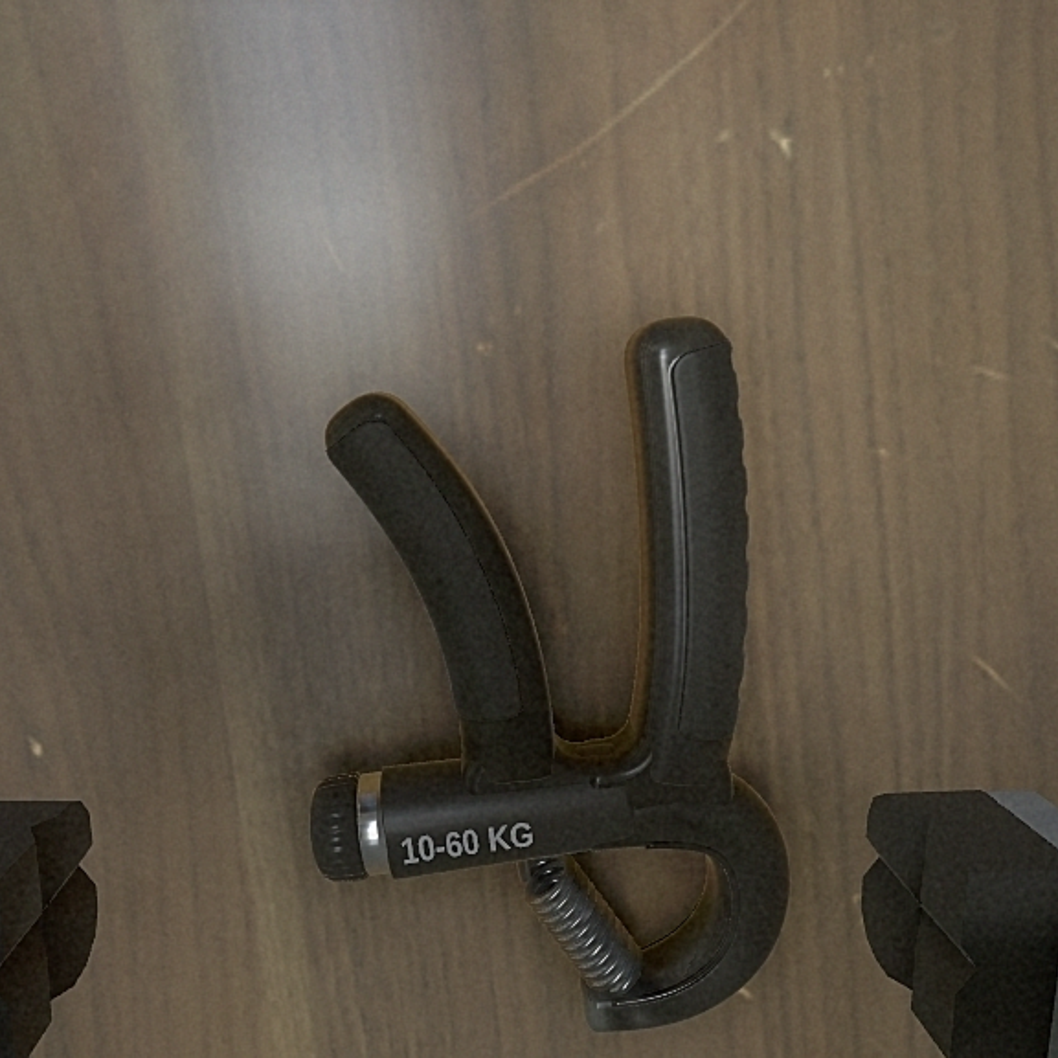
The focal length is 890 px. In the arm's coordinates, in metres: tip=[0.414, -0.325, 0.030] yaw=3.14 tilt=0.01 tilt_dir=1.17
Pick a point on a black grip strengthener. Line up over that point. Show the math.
Black grip strengthener: at (654, 790)
Where the gripper would land: (474, 617)
Error right in the image ≈ 0.037 m
Error up in the image ≈ -0.039 m
Image right, in the arm's axes = (cos(yaw), sin(yaw)) = (cos(3.14), sin(3.14)) = (-1.000, 0.002)
Image up, in the arm's axes = (-sin(yaw), cos(yaw)) = (-0.002, -1.000)
Move = error right · image right + error up · image up = 0.037 · (-1.000, 0.002) + (-0.039) · (-0.002, -1.000) = (-0.037, 0.039) m
Target = tip + move = (0.414, -0.325) + (-0.037, 0.039) = (0.377, -0.286) m
Distance to move = √((-0.037)² + 0.039²) = 0.054 m
Lined up before the move (within 0.02 m)? 0.054 ≥ 0.02, so no
